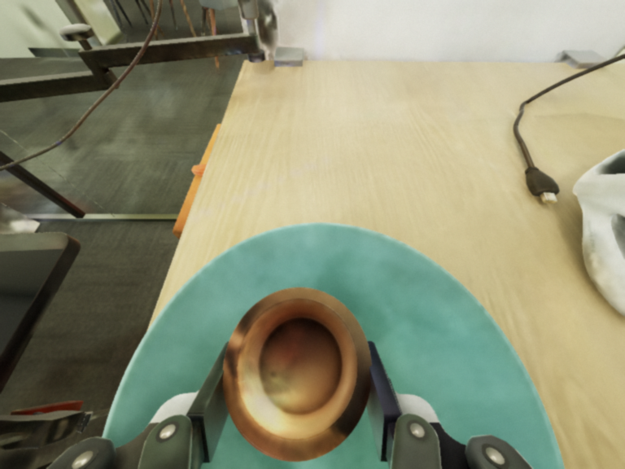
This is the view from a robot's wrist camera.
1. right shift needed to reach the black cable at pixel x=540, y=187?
yes
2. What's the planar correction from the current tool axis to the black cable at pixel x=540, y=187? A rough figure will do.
Right by 24 centimeters / up by 9 centimeters.
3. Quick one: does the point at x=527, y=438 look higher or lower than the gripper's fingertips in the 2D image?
Lower.
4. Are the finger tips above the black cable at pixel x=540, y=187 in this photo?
No.
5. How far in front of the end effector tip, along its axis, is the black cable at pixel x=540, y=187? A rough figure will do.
Roughly 13 centimeters.
